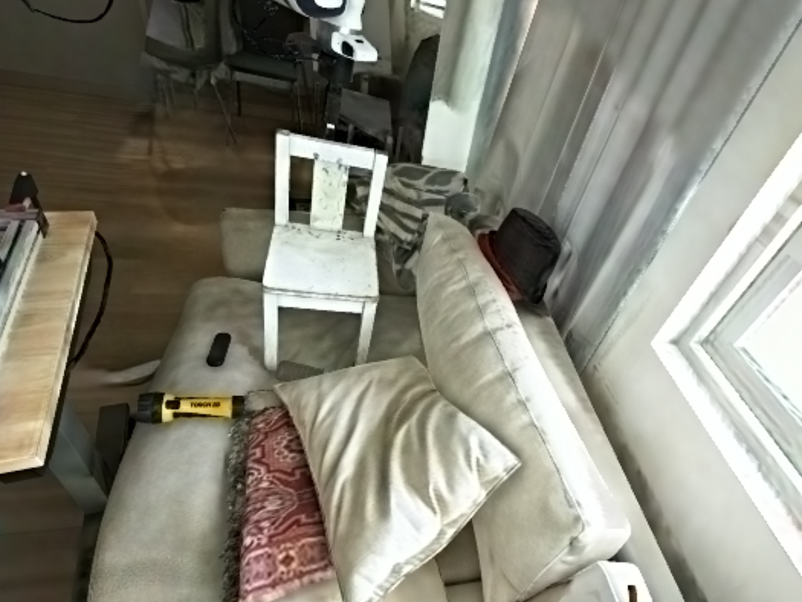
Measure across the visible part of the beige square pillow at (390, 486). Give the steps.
Physical size ≈ 34.5 cm
Endpoints: (320, 509), (508, 449)
Size in pixels = √((508 - 320)² + (509 - 449)²) = 197 px
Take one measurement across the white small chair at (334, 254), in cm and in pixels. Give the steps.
Physical size ≈ 26.6 cm
Endpoints: (268, 250), (375, 257)
Size in pixels = √((375 - 268)² + (257 - 250)²) = 107 px
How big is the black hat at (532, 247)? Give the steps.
Physical size ≈ 15.8 cm
Endpoints: (506, 274), (552, 229)
Size in pixels = √((552 - 506)² + (274 - 229)²) = 64 px
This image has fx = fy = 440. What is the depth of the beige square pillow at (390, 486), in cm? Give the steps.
Distance = focal length · physical size / size in pixels = 440 · 34.5 / 197 = 77.1 cm
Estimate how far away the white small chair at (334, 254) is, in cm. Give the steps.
Distance = focal length · physical size / size in pixels = 440 · 26.6 / 107 = 109.4 cm
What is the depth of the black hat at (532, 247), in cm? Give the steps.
Distance = focal length · physical size / size in pixels = 440 · 15.8 / 64 = 108.6 cm
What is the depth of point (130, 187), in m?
2.366
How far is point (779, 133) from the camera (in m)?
0.608
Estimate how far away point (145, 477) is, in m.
0.869
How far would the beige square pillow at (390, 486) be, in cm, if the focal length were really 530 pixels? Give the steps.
Distance = focal length · physical size / size in pixels = 530 · 34.5 / 197 = 92.8 cm
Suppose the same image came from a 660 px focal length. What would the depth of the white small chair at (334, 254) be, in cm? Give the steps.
Distance = focal length · physical size / size in pixels = 660 · 26.6 / 107 = 164.1 cm
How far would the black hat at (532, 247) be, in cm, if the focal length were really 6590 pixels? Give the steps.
Distance = focal length · physical size / size in pixels = 6590 · 15.8 / 64 = 1626.9 cm
